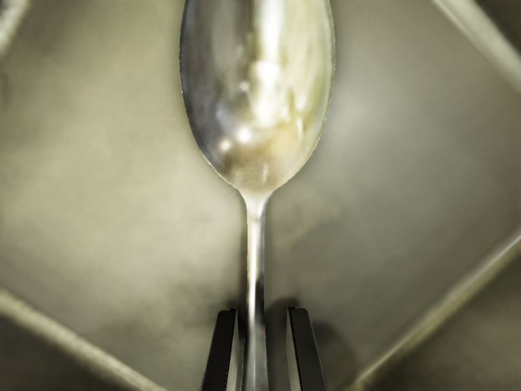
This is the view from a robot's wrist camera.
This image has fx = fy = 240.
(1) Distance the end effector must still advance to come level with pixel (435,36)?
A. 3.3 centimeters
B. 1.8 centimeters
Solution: B
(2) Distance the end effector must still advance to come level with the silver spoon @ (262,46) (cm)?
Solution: 0.9 centimeters
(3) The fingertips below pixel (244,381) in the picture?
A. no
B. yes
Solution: A
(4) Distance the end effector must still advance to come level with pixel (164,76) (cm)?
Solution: 1.7 centimeters
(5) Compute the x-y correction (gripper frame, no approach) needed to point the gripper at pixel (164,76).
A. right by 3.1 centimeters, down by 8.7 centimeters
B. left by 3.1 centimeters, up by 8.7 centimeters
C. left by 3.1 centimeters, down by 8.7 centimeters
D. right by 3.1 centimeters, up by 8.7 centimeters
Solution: B
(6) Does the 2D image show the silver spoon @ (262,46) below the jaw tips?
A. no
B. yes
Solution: A
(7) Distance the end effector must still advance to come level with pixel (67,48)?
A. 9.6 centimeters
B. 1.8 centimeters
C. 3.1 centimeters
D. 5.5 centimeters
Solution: B
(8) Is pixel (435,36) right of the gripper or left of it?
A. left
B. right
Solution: B
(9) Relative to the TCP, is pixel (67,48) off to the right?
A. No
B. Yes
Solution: A
